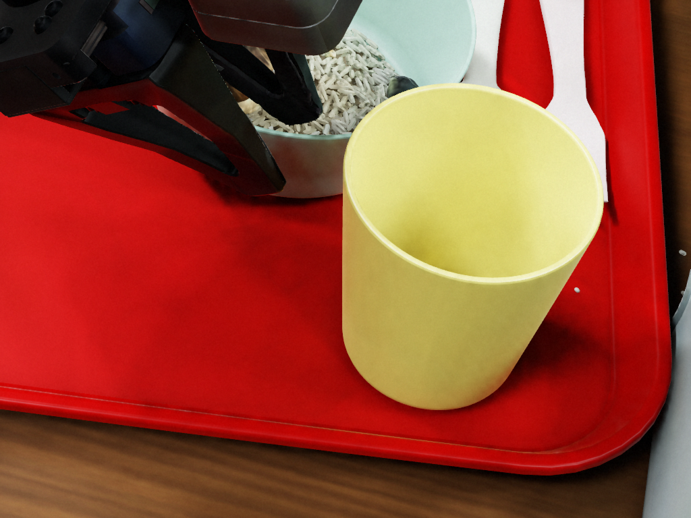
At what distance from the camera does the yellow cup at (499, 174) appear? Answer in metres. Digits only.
0.535

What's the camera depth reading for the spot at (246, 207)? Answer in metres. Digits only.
0.585

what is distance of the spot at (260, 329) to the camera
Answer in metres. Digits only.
0.554

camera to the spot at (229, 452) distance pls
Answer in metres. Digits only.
0.529

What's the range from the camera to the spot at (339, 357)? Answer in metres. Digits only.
0.551

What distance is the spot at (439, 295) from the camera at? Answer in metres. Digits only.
0.478

